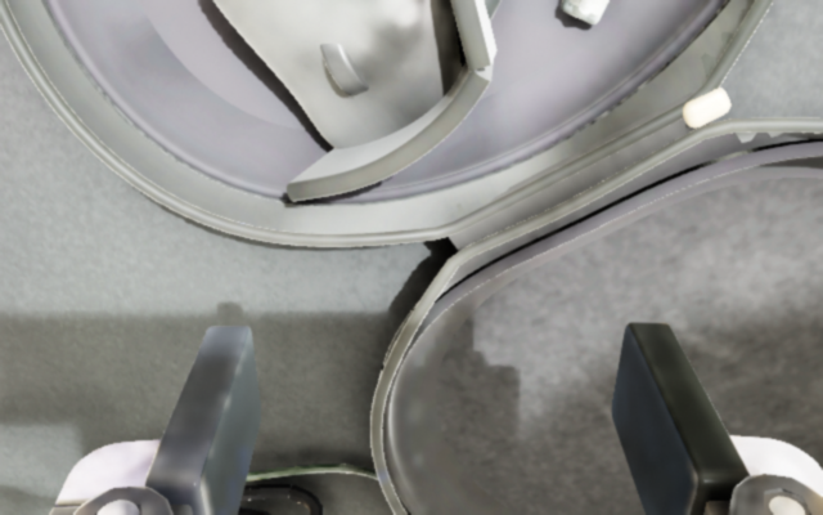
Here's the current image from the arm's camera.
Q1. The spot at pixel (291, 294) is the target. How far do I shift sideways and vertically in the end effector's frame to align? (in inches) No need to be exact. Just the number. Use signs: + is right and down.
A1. [-2, +2]

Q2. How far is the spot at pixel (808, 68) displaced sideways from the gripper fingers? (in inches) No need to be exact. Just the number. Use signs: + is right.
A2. +4

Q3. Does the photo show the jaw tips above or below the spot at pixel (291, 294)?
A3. Below.

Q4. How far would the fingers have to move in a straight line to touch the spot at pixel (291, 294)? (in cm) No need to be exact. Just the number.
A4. 13

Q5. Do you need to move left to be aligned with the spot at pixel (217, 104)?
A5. Yep.

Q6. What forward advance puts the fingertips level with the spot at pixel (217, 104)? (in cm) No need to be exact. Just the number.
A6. 11

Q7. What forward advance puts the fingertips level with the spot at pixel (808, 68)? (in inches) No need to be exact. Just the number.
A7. 4

